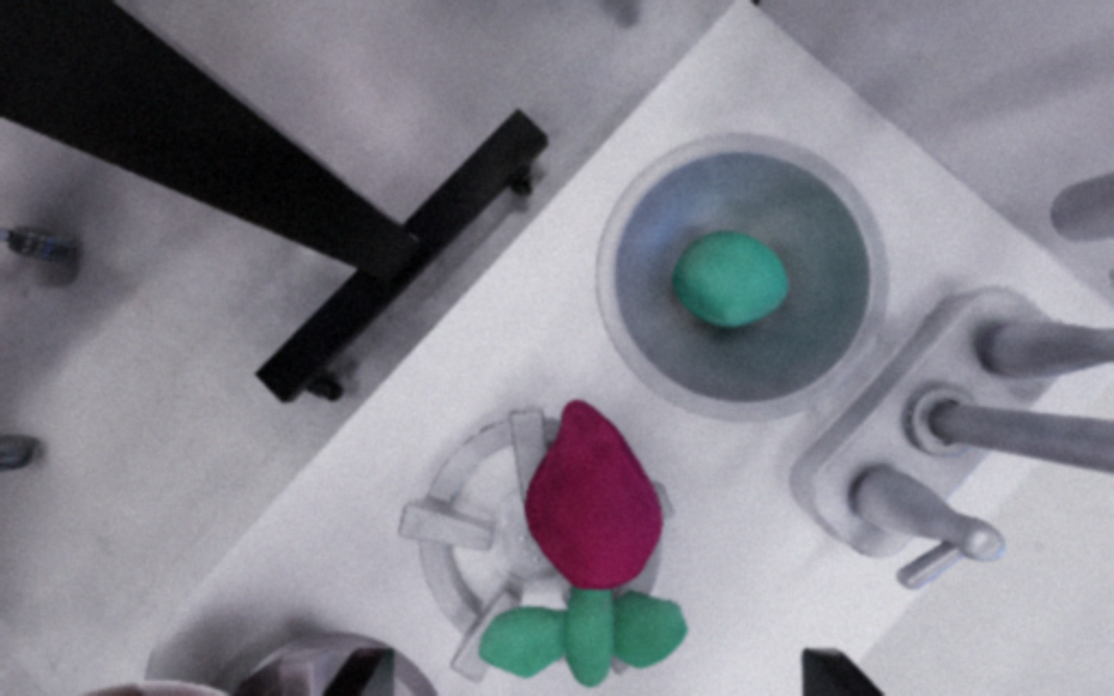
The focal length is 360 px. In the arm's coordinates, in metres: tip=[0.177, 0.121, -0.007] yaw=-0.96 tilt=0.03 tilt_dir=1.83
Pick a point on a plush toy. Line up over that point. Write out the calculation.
Plush toy: at (575, 507)
Going straight down, the gripper lands at: (580, 529)
Gap right in the image ≈ -0.002 m
Gap up in the image ≈ 0.008 m
Image right, in the arm's axes = (cos(yaw), sin(yaw)) = (cos(-0.96), sin(-0.96)) = (0.574, -0.819)
Image up, in the arm's axes = (-sin(yaw), cos(yaw)) = (0.819, 0.574)
Move = gap right × image right + gap up × image up = -0.002 × (0.574, -0.819) + 0.008 × (0.819, 0.574) = (0.005, 0.006) m
New position = tip + move = (0.177, 0.121) + (0.005, 0.006) = (0.182, 0.127) m
Distance to move = √(0.005² + 0.006²) = 0.008 m
Lined up before moving (within 0.02 m)? 0.008 < 0.02, so yes
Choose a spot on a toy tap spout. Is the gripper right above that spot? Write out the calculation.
Toy tap spout: at (1032, 431)
Going straight down, the gripper lands at: (580, 529)
Gap right in the image ≈ 0.176 m
Gap up in the image ≈ 0.038 m
Image right, in the arm's axes = (cos(yaw), sin(yaw)) = (cos(-0.96), sin(-0.96)) = (0.574, -0.819)
Image up, in the arm's axes = (-sin(yaw), cos(yaw)) = (0.819, 0.574)
Move = gap right × image right + gap up × image up = 0.176 × (0.574, -0.819) + 0.038 × (0.819, 0.574) = (0.132, -0.122) m
New position = tip + move = (0.177, 0.121) + (0.132, -0.122) = (0.309, -0.001) m
Distance to move = √(0.132² + (-0.122)²) = 0.180 m
Lined up (within 0.02 m)? 0.180 ≥ 0.02, so no
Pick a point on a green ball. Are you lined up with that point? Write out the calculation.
Green ball: at (732, 296)
Going straight down, the gripper lands at: (580, 529)
Gap right in the image ≈ 0.090 m
Gap up in the image ≈ 0.102 m
Image right, in the arm's axes = (cos(yaw), sin(yaw)) = (cos(-0.96), sin(-0.96)) = (0.574, -0.819)
Image up, in the arm's axes = (-sin(yaw), cos(yaw)) = (0.819, 0.574)
Move = gap right × image right + gap up × image up = 0.090 × (0.574, -0.819) + 0.102 × (0.819, 0.574) = (0.135, -0.015) m
New position = tip + move = (0.177, 0.121) + (0.135, -0.015) = (0.312, 0.106) m
Distance to move = √(0.135² + (-0.015)²) = 0.136 m
Lined up (within 0.02 m)? 0.136 ≥ 0.02, so no
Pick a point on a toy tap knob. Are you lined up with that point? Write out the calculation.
Toy tap knob: at (1067, 351)
Going straight down, the gripper lands at: (580, 529)
Gap right in the image ≈ 0.209 m
Gap up in the image ≈ 0.070 m
Image right, in the arm's axes = (cos(yaw), sin(yaw)) = (cos(-0.96), sin(-0.96)) = (0.574, -0.819)
Image up, in the arm's axes = (-sin(yaw), cos(yaw)) = (0.819, 0.574)
Move = gap right × image right + gap up × image up = 0.209 × (0.574, -0.819) + 0.070 × (0.819, 0.574) = (0.177, -0.131) m
New position = tip + move = (0.177, 0.121) + (0.177, -0.131) = (0.354, -0.010) m
Distance to move = √(0.177² + (-0.131)²) = 0.220 m
Lined up (within 0.02 m)? 0.220 ≥ 0.02, so no
